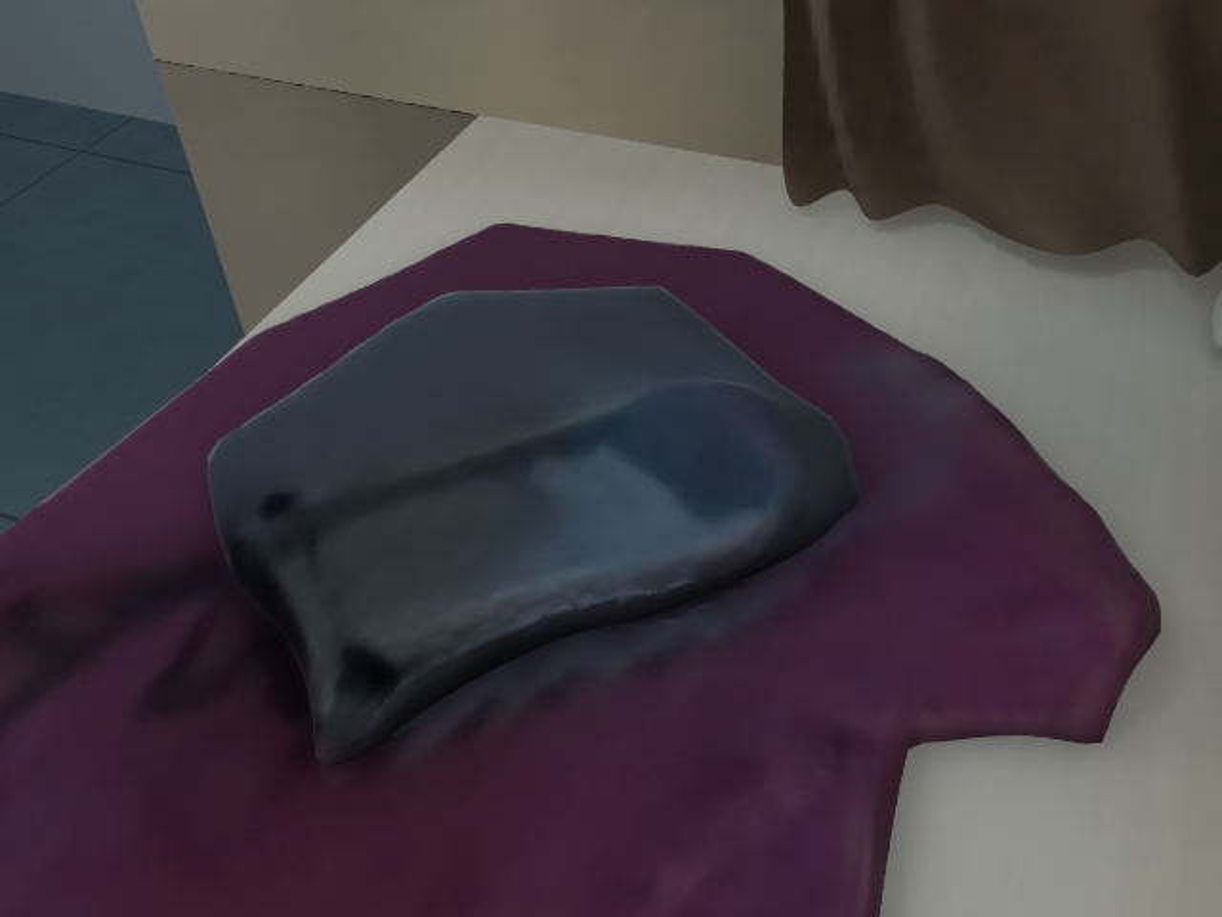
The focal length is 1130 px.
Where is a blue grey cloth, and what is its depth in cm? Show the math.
Location: (573, 499)
Endpoints: (250, 595), (754, 362)
Size in the image = √((754 - 250)² + (595 - 362)²) = 555 px
Actual size ≈ 17.5 cm
Distance = focal length · actual size / size in the image = 1130 · 17.5 / 555 = 35.6 cm
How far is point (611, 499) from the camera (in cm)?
33.5
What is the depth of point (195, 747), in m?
0.318
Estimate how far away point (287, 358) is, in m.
0.441
